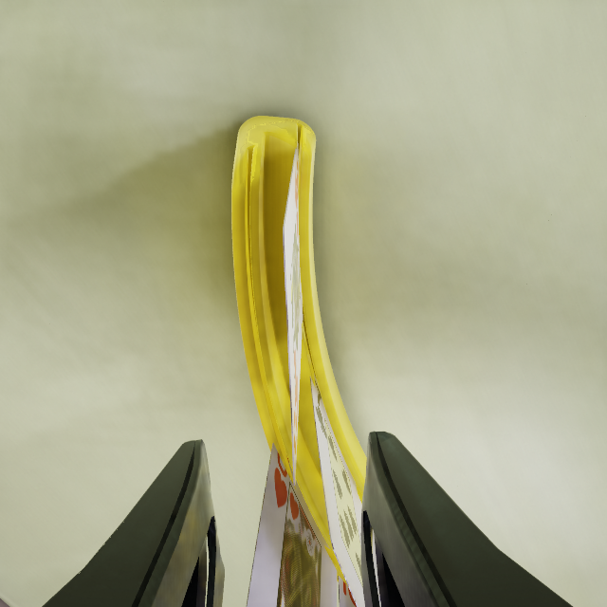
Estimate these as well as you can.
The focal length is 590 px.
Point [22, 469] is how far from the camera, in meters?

0.250 m

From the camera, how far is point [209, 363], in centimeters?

23.1 cm

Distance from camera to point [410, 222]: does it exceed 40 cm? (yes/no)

no

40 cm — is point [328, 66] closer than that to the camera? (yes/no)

yes

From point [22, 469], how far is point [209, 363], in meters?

0.096 m

